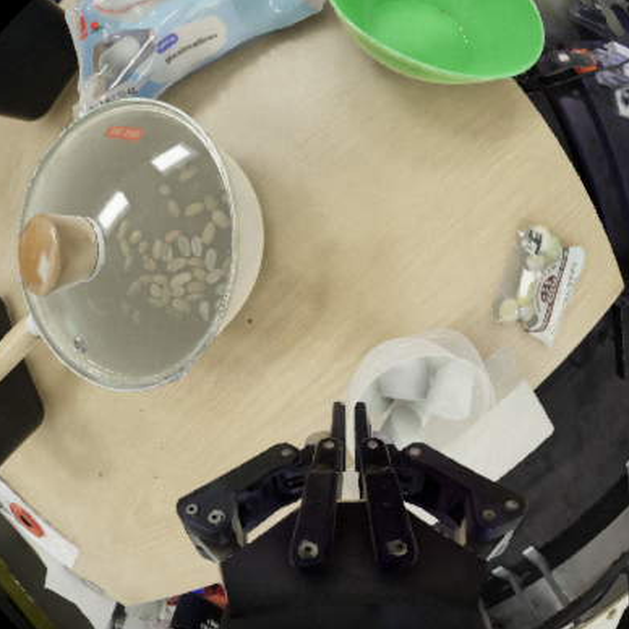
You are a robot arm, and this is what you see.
closer to camera: the spot at (174, 375) or the spot at (542, 470)?
The spot at (174, 375).
Say how much deeper the glass pot lid @ (107, 201) sits than the spot at (286, 555). In mm, please.
48 millimeters.
Determine whether the spot at (564, 407) is positioned at a distance of less than 500 millimeters from the camera.
No.
Is the spot at (383, 438) or the spot at (289, 17) the nearer one?
The spot at (383, 438).
